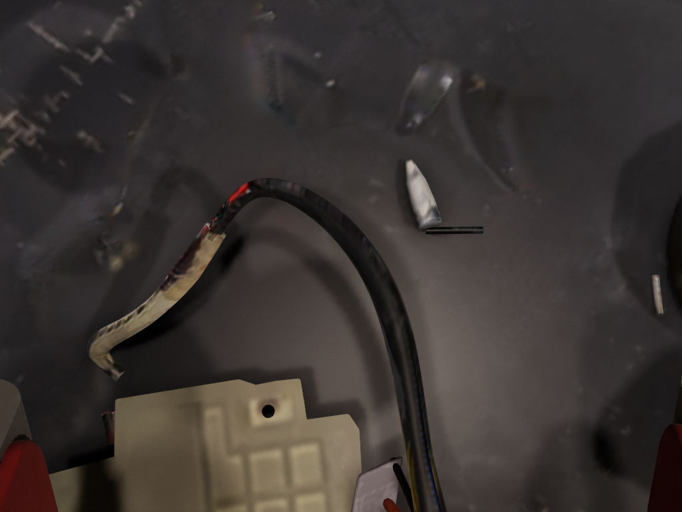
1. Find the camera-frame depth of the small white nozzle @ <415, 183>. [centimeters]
The depth is 22.2 cm.
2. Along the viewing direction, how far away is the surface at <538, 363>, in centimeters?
It's 21.6 cm away.
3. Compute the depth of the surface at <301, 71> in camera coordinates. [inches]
9.4 in, roughly.
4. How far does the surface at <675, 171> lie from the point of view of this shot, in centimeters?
Roughly 22.8 cm.
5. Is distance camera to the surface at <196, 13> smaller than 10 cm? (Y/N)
N
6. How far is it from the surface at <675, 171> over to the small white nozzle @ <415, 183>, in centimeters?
8.0 cm or so.
